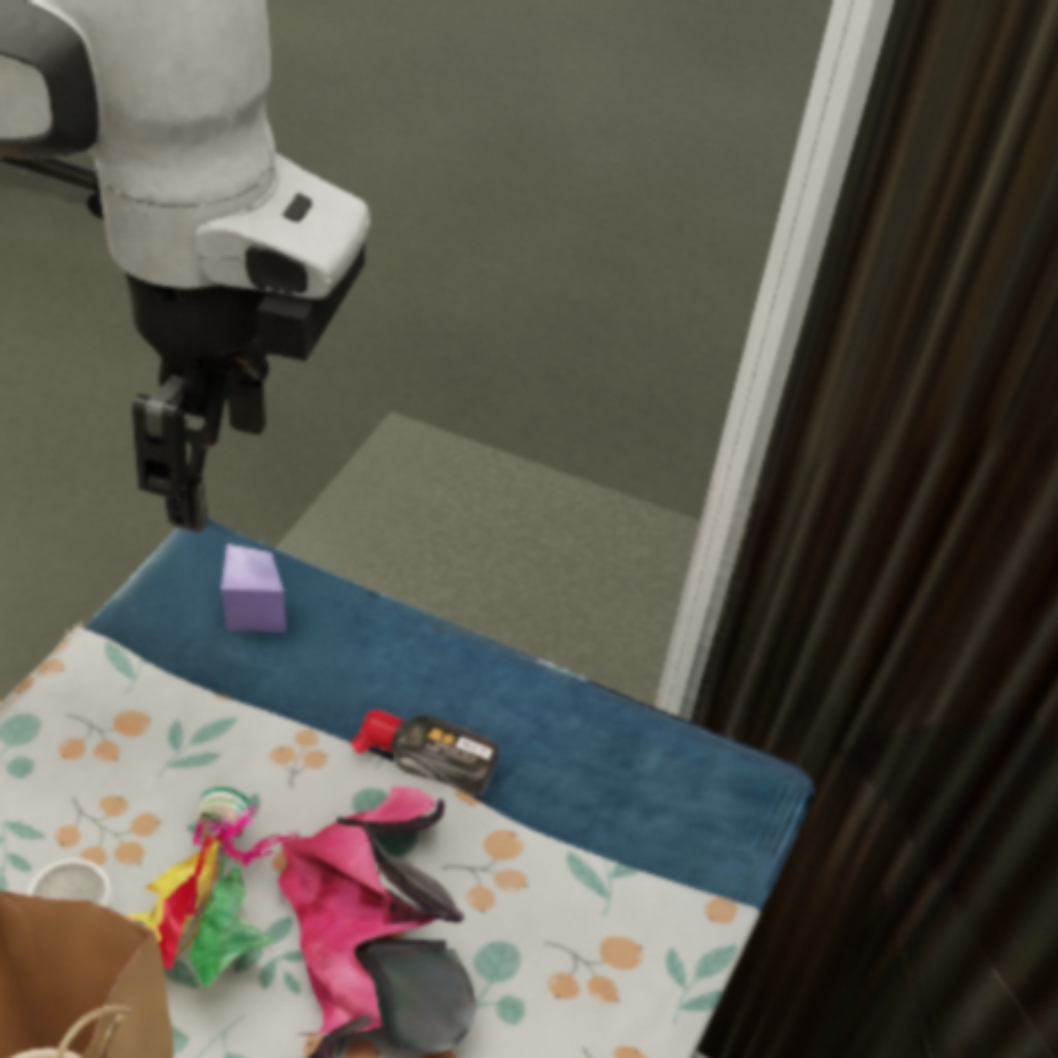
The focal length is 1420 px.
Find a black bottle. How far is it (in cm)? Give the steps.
Position in the image: (463, 756)
Edge pixels: (394, 735), (494, 771)
Apparent size = √((494 - 394)² + (771 - 735)²) = 106 px
Actual size ≈ 8.3 cm
Distance = focal length · actual size / apparent size = 1420 · 8.3 / 106 = 111.2 cm
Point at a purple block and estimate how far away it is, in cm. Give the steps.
Position in the image: (246, 579)
Edge pixels: (253, 548), (253, 630)
Apparent size = 630 - 548 = 82 px
Actual size ≈ 6.9 cm
Distance = focal length · actual size / apparent size = 1420 · 6.9 / 82 = 119.5 cm
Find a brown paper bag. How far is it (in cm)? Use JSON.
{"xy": [3, 984], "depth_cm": 83.9}
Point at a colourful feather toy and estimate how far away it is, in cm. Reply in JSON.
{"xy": [219, 920], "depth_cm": 97.4}
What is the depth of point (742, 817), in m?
1.095
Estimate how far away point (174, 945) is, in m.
0.919
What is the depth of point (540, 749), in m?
1.137
